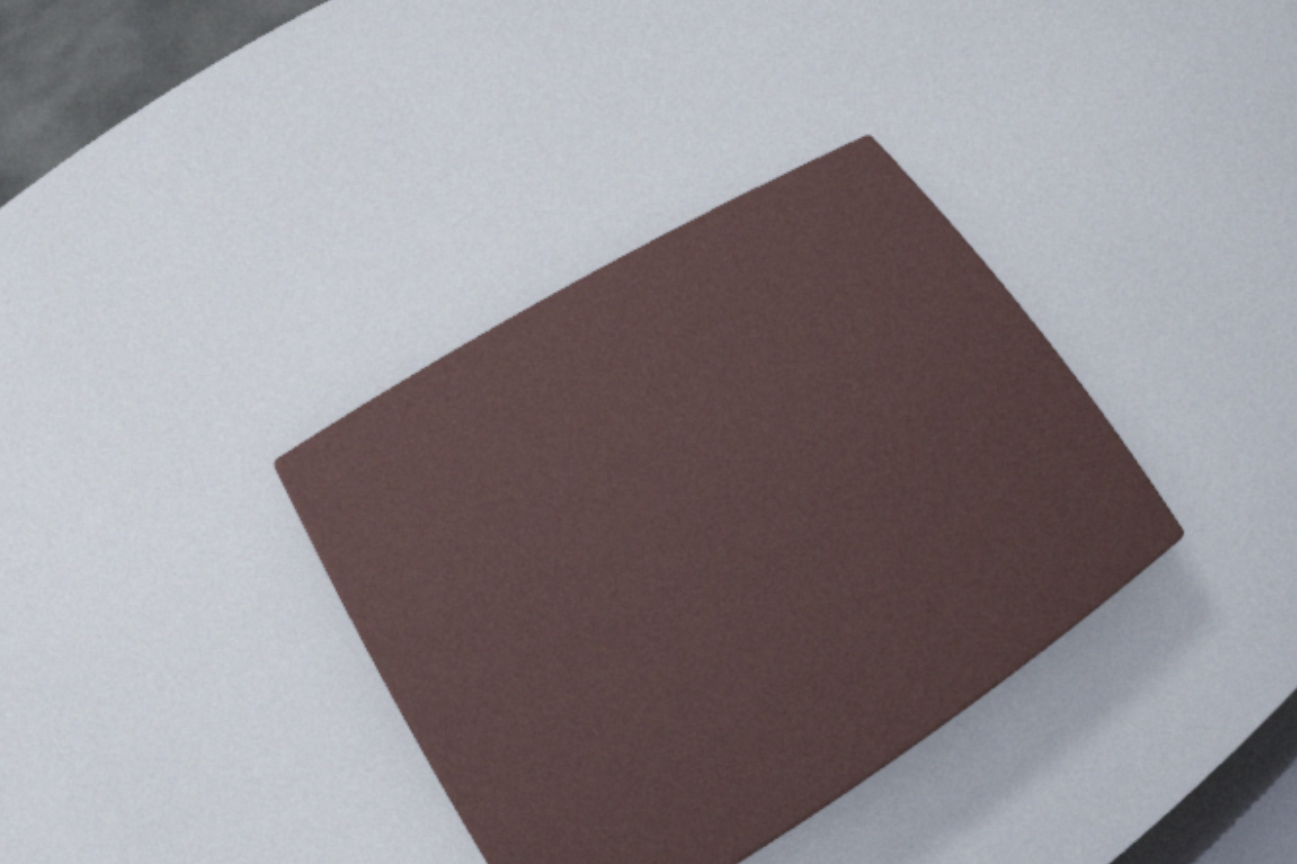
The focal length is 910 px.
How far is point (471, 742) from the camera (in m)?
0.32
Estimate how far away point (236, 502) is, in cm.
39.5
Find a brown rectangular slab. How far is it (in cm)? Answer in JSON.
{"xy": [722, 531], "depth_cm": 33.2}
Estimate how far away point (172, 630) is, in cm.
38.2
